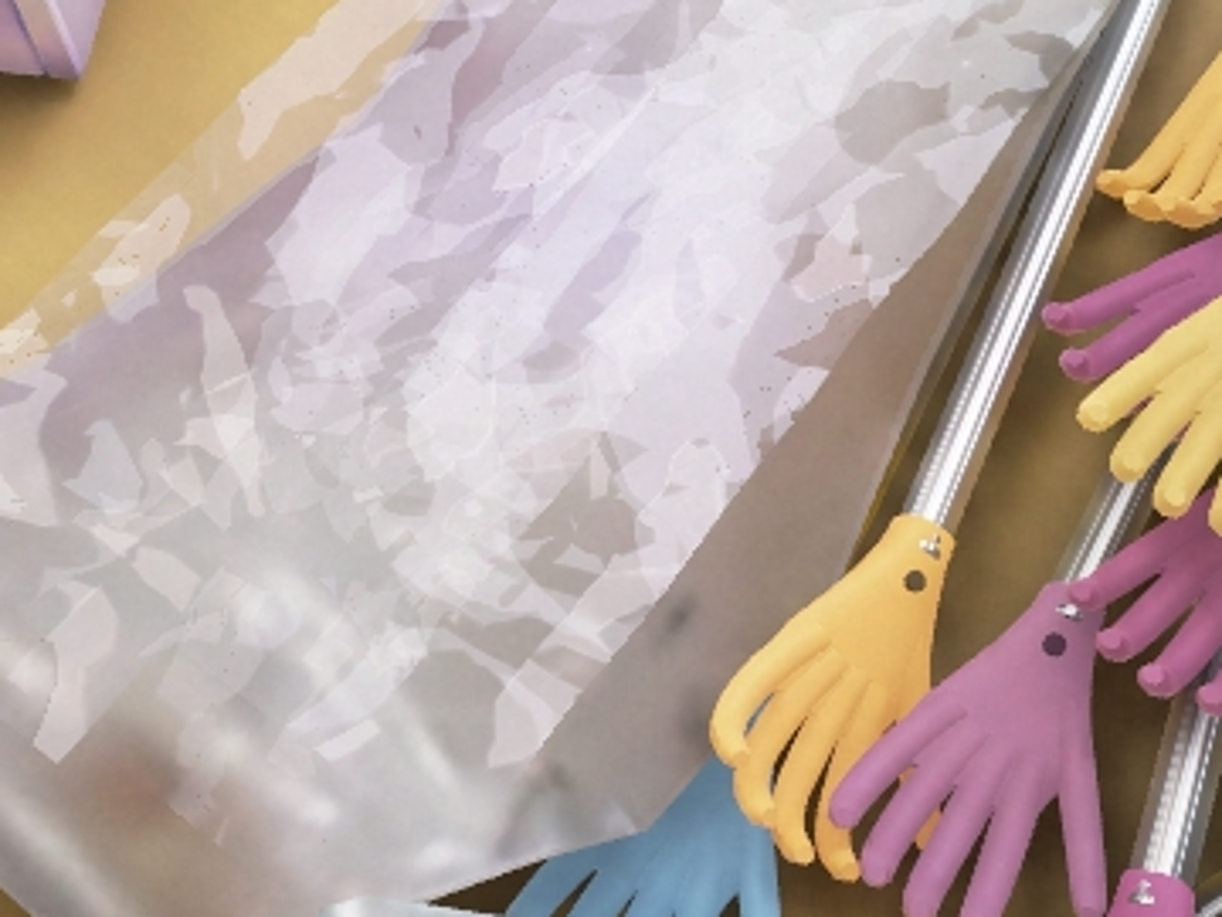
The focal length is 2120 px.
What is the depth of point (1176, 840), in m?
0.325
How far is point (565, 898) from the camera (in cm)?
34.2
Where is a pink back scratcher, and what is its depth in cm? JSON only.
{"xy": [1026, 691], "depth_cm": 34.4}
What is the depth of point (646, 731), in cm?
33.9
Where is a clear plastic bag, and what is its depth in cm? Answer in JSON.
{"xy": [215, 568], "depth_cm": 32.9}
